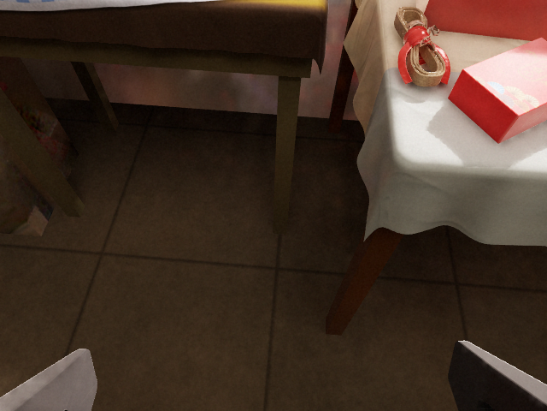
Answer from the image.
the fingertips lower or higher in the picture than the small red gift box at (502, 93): lower
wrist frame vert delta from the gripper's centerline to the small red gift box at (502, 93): 3.2 cm up
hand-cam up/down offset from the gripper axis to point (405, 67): 5.1 cm up
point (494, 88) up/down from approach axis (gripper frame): 3.6 cm up
